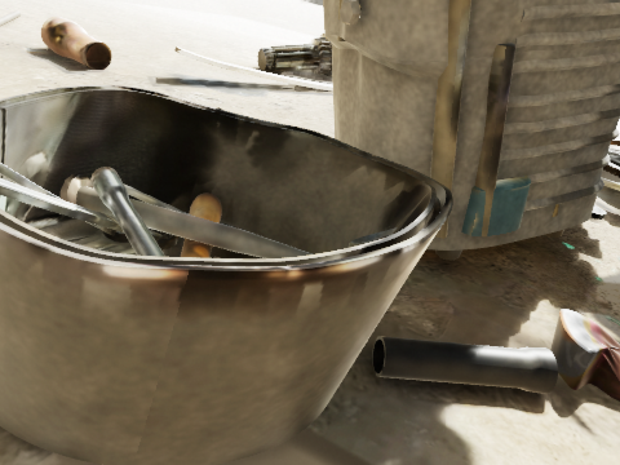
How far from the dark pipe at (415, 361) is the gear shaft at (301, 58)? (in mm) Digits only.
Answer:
1142
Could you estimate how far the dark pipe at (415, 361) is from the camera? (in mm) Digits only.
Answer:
438
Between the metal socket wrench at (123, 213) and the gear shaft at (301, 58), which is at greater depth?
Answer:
gear shaft
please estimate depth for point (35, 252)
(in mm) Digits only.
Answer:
255
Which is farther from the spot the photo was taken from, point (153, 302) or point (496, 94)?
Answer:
point (496, 94)
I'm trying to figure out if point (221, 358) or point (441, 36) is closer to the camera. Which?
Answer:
point (221, 358)
